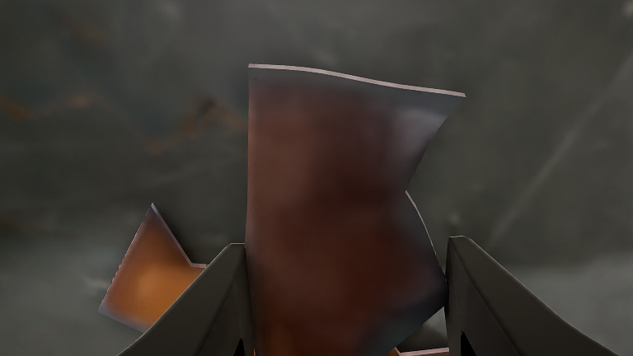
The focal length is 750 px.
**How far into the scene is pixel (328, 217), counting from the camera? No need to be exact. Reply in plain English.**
The image puts pixel (328, 217) at a depth of 0.11m.

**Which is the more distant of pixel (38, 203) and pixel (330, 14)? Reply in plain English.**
When pixel (38, 203) and pixel (330, 14) are compared by camera distance, the farther is pixel (38, 203).

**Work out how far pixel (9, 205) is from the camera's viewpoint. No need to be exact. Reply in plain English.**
From where the picture was taken, pixel (9, 205) is about 0.15m away.

